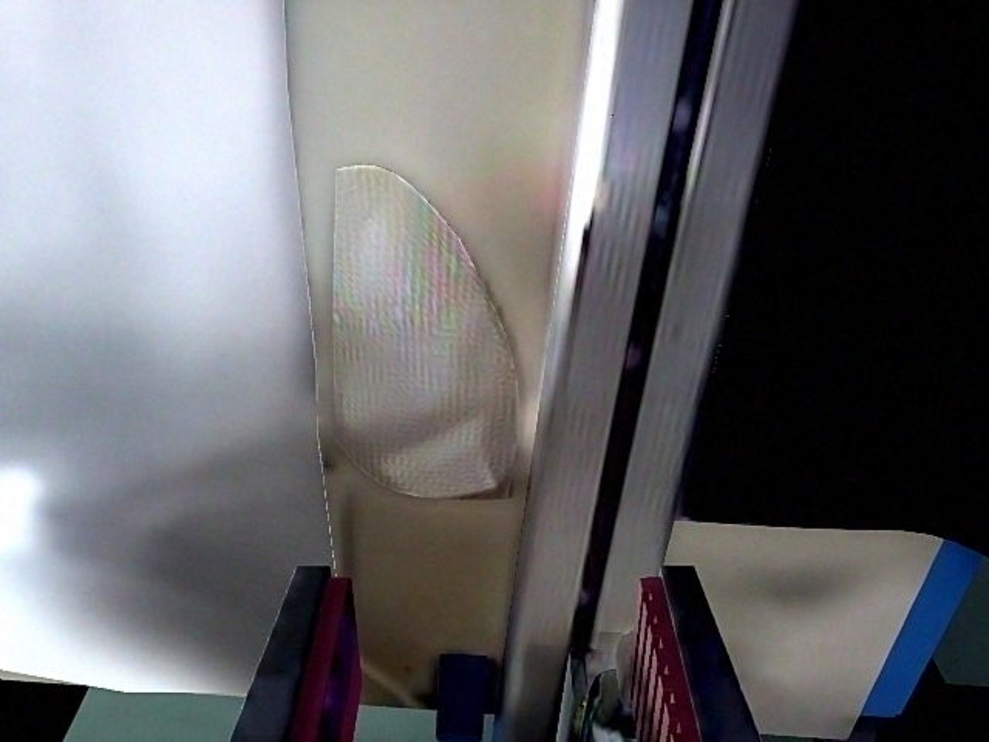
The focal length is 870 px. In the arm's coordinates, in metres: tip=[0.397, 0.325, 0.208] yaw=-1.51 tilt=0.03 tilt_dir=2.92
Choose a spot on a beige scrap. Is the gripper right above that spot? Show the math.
Beige scrap: at (424, 340)
Going straight down, the gripper lands at: (500, 117)
Error right in the image ≈ -0.034 m
Error up in the image ≈ -0.099 m
Image right, in the arm's axes = (cos(yaw), sin(yaw)) = (cos(-1.51), sin(-1.51)) = (0.061, -0.998)
Image up, in the arm's axes = (-sin(yaw), cos(yaw)) = (0.998, 0.061)
Move = error right × image right + error up × image up = -0.034 × (0.061, -0.998) + (-0.099) × (0.998, 0.061) = (-0.101, 0.028) m
Target = tip + move = (0.397, 0.325) + (-0.101, 0.028) = (0.296, 0.353) m
Distance to move = √((-0.101)² + 0.028²) = 0.105 m
Lined up (within 0.02 m)? 0.105 ≥ 0.02, so no
